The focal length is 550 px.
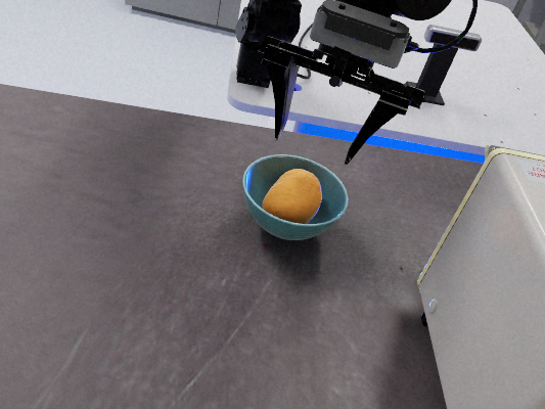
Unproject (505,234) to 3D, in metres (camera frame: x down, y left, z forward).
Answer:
(0.023, -0.177, 0.424)

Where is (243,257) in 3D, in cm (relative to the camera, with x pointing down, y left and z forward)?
(5.7, 3.1, 59.5)

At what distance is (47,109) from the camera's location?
716 mm

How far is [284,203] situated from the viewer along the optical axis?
1.895ft

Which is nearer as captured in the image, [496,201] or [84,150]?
[496,201]

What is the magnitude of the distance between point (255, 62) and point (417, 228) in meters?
0.360

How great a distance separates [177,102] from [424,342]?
5.806ft

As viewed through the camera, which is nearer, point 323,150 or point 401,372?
point 401,372

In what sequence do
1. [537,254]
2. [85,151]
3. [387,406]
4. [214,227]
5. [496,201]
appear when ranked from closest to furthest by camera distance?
[537,254]
[496,201]
[387,406]
[214,227]
[85,151]

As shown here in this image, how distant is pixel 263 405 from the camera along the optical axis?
1.547ft

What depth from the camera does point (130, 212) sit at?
0.609 m

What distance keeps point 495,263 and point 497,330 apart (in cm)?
5.2

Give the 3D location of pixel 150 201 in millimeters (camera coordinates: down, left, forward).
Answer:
(-3, 140, 628)

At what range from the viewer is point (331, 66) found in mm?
534

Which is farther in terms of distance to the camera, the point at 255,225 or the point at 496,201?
the point at 255,225

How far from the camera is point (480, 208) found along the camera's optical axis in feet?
1.545

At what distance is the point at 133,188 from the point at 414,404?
37.8 cm

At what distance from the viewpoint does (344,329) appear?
550mm

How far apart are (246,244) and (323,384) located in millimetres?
178

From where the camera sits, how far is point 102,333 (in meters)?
0.490

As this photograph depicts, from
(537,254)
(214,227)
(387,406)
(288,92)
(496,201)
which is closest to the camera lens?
(537,254)

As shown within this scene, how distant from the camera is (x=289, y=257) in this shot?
0.609 meters

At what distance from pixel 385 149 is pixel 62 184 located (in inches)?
17.76
